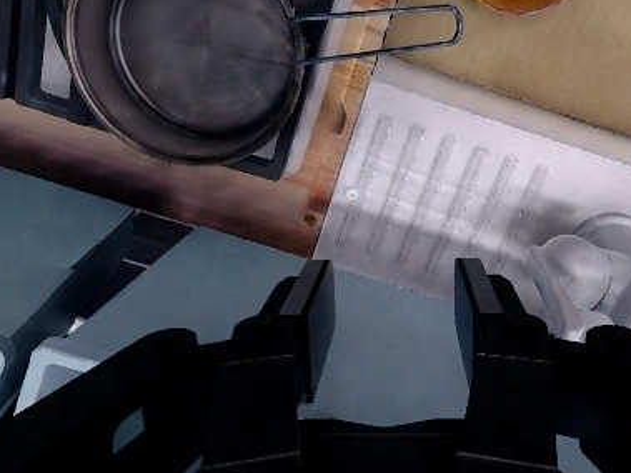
In this photo, of the surface at x=546, y=428 and the silver metal pot at x=178, y=92, the more distant one is the silver metal pot at x=178, y=92.
In this photo, of the surface at x=197, y=117 and the surface at x=34, y=165, the more distant one is the surface at x=34, y=165.
In this photo, of the surface at x=432, y=209 and the surface at x=247, y=288, the more distant one is the surface at x=432, y=209.
Measured from the camera, the surface at x=170, y=257 is 0.236 metres away.
Measured from the camera, the surface at x=368, y=300 is 0.250 metres away.
Measured point to point, the silver metal pot at x=178, y=92 and the surface at x=247, y=288 are 0.101 metres apart.
